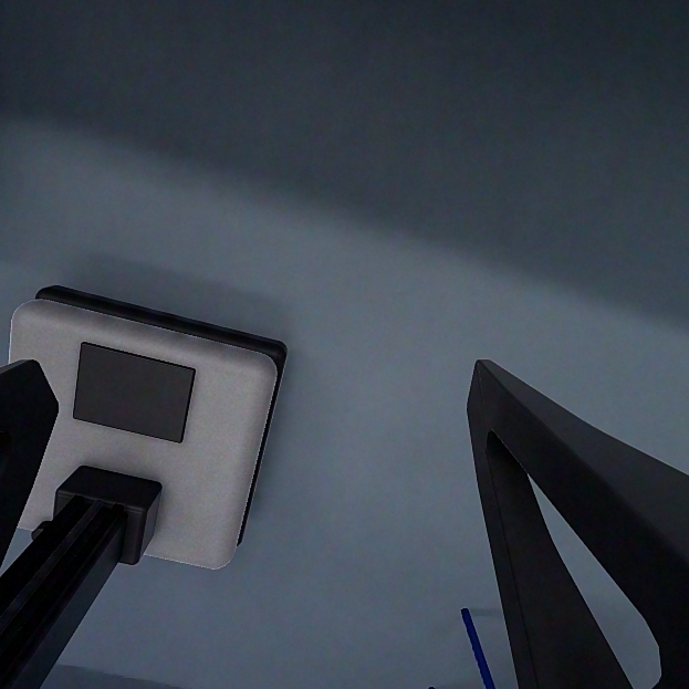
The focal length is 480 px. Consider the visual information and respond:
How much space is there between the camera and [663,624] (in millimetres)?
44

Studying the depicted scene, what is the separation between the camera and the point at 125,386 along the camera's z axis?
85.0 cm

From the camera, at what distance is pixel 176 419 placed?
86.9cm

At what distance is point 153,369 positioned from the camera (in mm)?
841

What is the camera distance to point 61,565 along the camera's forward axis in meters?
0.70

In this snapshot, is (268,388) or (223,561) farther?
(223,561)

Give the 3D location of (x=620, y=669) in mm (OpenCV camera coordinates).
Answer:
(42, 49, 73)

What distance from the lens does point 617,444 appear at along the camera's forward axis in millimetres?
61

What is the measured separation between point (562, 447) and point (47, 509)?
3.611 feet

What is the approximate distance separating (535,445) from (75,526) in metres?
0.86

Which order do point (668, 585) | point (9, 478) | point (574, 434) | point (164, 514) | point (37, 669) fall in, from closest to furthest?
point (668, 585) < point (574, 434) < point (9, 478) < point (37, 669) < point (164, 514)

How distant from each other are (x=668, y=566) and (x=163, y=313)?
0.98 m

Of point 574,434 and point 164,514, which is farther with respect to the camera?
point 164,514

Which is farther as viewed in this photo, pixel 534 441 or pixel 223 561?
pixel 223 561

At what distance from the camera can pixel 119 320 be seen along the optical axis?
867mm

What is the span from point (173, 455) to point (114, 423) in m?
0.12

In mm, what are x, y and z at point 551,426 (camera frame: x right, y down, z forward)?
(28, 11, 66)

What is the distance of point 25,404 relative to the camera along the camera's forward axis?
3.73 inches

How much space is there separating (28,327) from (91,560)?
401 mm

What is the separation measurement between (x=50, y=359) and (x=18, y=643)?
0.44 meters

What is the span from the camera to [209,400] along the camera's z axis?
0.86 metres

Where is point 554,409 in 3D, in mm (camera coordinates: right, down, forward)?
(31, 10, 72)

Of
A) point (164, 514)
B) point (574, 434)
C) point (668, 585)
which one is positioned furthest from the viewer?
point (164, 514)
